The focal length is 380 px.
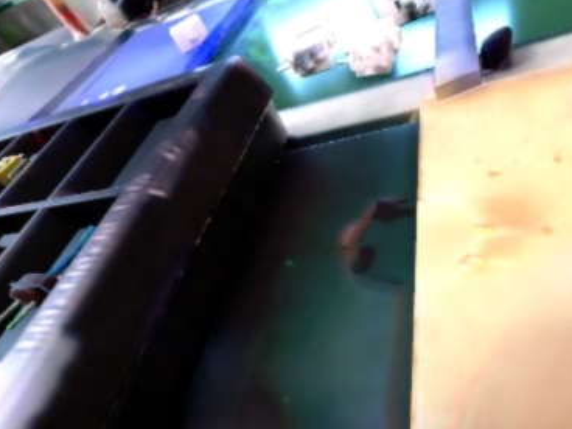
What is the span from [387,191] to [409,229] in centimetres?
3.8

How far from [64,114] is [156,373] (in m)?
0.284

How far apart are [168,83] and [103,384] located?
0.228 metres

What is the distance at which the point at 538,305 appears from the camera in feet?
0.456

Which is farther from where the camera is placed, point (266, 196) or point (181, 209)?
point (266, 196)

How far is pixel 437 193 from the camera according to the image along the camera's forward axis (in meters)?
0.213

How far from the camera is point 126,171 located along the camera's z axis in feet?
0.988

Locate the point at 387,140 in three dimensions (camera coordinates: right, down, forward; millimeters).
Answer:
(76, -48, 276)

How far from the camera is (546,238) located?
0.159 m

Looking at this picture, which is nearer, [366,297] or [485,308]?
[485,308]

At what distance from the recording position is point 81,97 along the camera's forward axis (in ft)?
2.291

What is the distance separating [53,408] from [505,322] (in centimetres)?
18.5

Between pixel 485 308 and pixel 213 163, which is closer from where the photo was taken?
pixel 485 308

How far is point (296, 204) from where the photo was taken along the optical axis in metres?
0.273

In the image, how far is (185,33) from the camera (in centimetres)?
58.9

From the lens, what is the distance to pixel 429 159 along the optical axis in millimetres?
236

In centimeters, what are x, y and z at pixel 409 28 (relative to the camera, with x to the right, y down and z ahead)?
(12.6, -17.2, 39.4)
